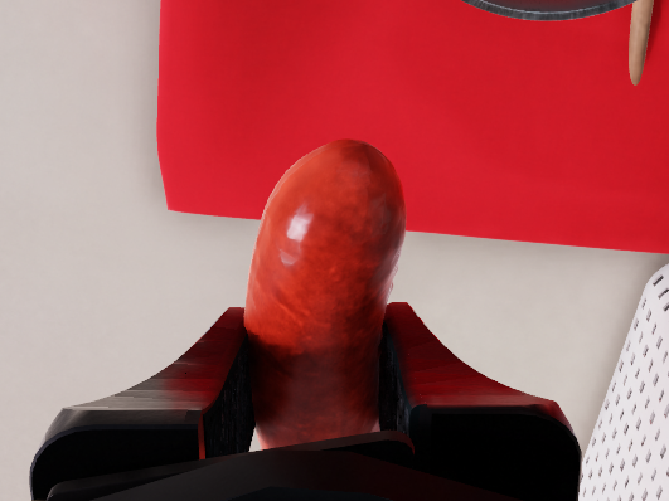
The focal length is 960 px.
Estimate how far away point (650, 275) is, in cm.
32.9
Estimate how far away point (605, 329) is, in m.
0.342
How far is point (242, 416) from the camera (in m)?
0.185
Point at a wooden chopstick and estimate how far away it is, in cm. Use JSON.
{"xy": [635, 45], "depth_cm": 27.4}
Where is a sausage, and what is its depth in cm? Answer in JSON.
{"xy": [334, 366], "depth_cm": 18.2}
